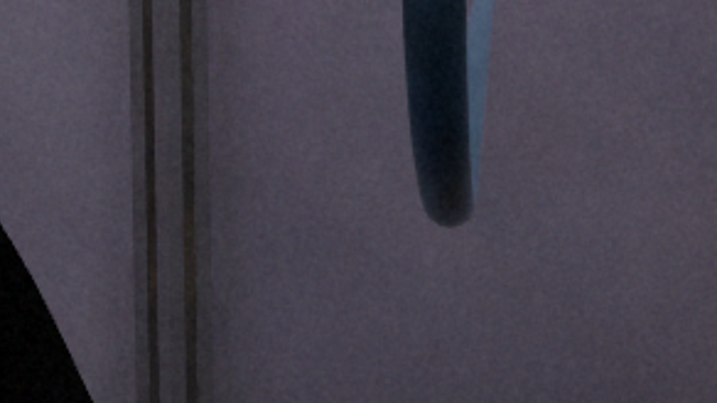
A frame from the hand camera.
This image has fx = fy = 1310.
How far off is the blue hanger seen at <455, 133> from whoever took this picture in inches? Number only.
3.1
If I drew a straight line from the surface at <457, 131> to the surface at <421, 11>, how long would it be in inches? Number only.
0.3
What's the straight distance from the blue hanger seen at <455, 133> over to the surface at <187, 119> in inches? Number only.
25.8
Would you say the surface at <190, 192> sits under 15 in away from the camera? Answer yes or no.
no
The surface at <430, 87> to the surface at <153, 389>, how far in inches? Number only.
26.9
